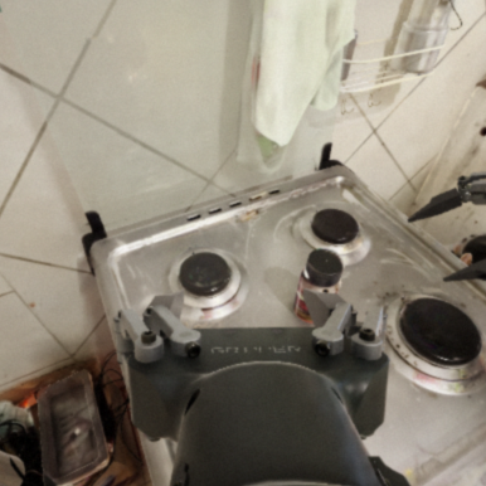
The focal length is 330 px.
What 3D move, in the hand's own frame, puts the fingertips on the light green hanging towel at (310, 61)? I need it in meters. 0.118 metres to the right, then 0.260 metres up, then 0.344 metres forward
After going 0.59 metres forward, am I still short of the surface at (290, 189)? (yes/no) no
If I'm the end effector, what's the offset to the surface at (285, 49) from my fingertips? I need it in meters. 0.071 metres to the right, then 0.259 metres up, then 0.297 metres forward
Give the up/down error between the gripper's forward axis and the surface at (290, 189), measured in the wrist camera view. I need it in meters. 0.063 metres up
